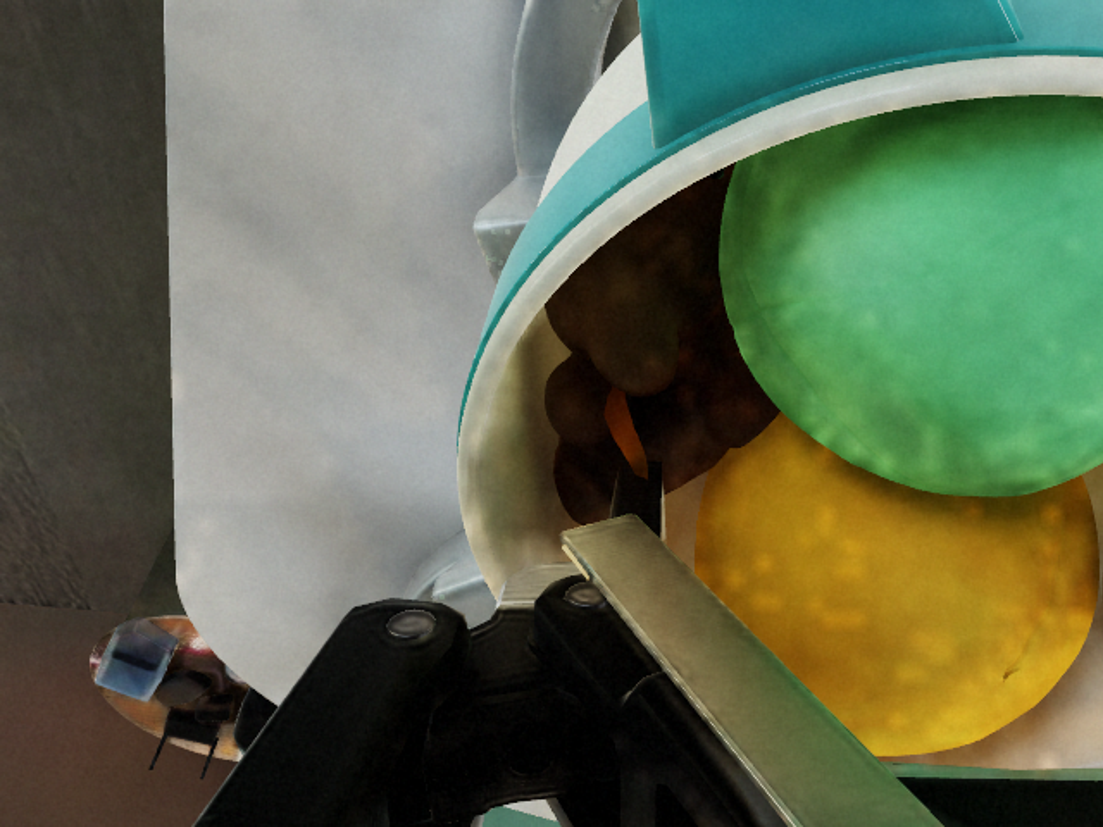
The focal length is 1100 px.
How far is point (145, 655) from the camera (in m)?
1.796
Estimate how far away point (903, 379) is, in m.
0.117
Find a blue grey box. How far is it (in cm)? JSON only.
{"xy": [138, 645], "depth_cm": 177.5}
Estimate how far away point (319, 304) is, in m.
0.228
